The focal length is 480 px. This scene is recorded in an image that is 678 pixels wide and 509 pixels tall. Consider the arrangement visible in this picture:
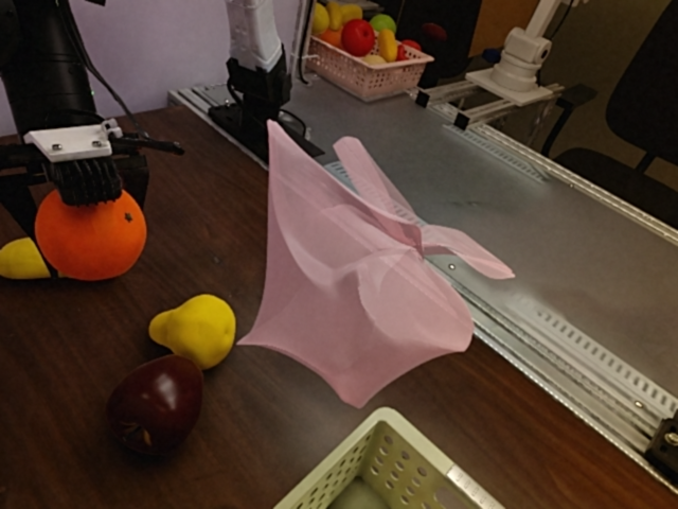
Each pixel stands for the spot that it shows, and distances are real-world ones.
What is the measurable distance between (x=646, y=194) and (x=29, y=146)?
1849 mm

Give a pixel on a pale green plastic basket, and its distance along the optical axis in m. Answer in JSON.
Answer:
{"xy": [359, 474], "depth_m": 0.424}

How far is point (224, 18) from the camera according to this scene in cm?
89.0

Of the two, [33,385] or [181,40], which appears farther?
[181,40]

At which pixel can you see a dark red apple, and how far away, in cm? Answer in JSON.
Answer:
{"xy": [167, 407], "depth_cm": 36.9}

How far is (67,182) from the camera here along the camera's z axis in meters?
0.298

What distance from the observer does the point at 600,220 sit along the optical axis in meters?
0.880

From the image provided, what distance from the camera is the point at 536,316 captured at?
0.636m

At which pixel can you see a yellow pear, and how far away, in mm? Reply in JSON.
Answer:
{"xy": [209, 328], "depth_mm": 438}

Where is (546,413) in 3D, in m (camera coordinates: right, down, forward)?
(0.226, 0.173, 0.526)

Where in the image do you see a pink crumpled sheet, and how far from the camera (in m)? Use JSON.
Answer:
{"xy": [391, 315], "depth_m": 0.403}

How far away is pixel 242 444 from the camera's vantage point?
1.399 ft

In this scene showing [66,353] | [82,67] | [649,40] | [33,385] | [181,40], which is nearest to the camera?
[82,67]

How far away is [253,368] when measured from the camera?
0.487m

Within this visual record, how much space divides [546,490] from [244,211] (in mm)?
485

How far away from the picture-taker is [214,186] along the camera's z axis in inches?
27.65

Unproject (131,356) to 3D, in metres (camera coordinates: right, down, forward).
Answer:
(-0.201, 0.099, 0.467)

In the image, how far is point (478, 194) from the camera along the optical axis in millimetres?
852

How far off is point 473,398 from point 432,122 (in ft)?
2.271

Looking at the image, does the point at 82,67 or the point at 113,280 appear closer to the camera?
the point at 82,67

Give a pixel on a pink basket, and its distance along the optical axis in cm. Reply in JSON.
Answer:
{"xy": [335, 50], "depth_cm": 105.2}

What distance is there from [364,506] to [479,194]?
1.944 feet
